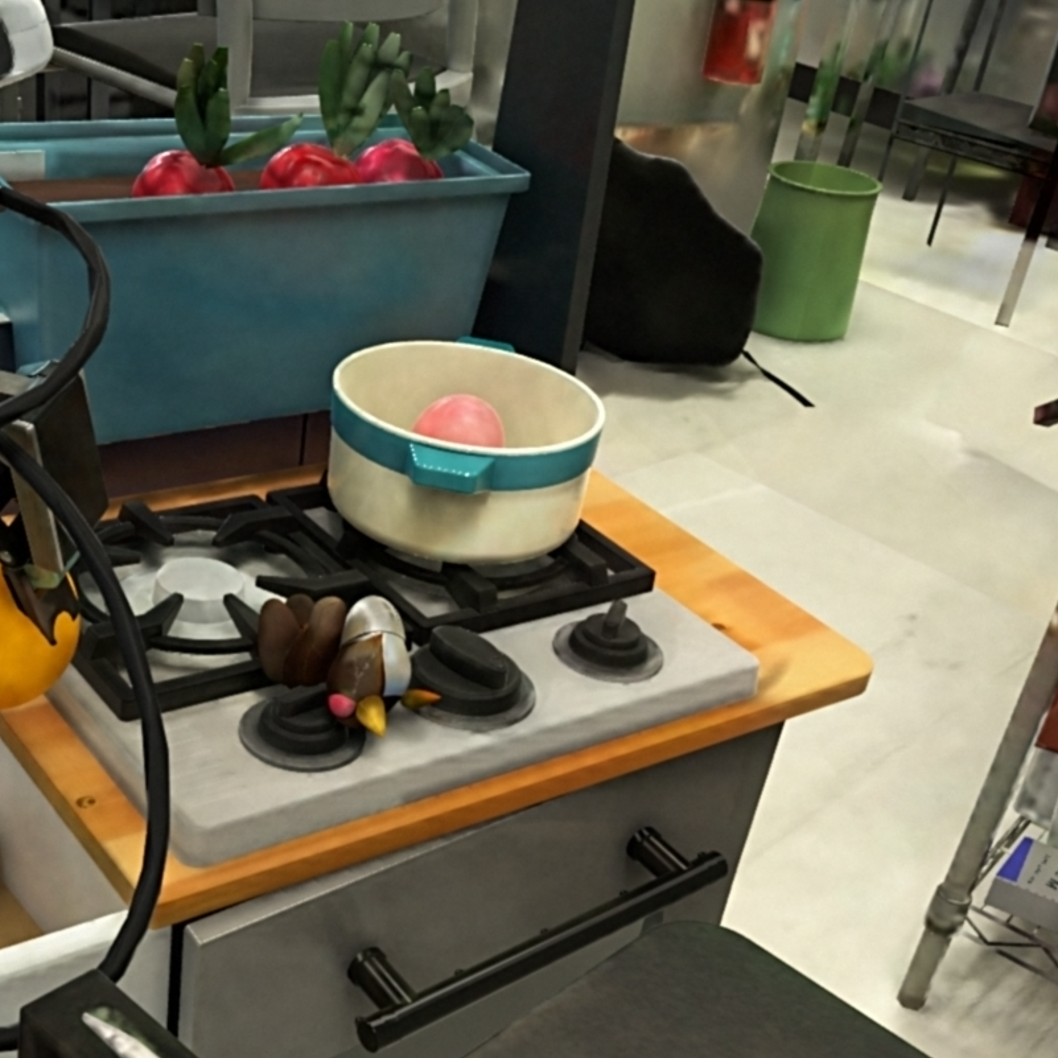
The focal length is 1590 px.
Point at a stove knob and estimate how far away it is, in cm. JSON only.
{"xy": [456, 667], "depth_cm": 65.0}
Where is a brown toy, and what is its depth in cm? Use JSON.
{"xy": [328, 635], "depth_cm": 61.0}
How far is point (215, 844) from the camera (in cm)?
57.1
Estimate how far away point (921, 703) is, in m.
1.879
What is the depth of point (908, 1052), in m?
0.346
